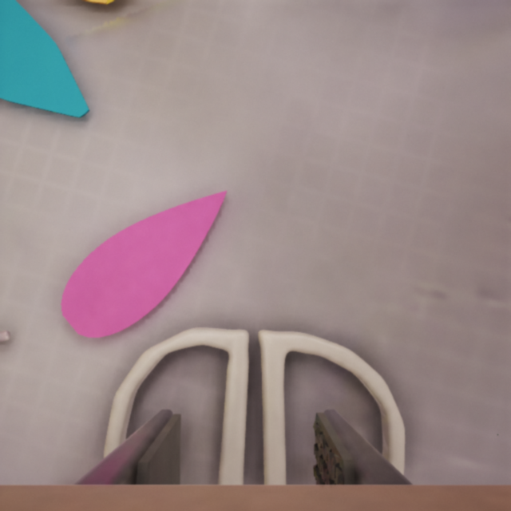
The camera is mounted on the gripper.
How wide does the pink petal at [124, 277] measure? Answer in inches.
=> 0.9 in
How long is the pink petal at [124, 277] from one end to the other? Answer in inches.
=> 2.5 in
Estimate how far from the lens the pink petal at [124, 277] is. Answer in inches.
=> 6.8 in
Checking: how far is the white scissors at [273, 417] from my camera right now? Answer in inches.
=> 6.4 in
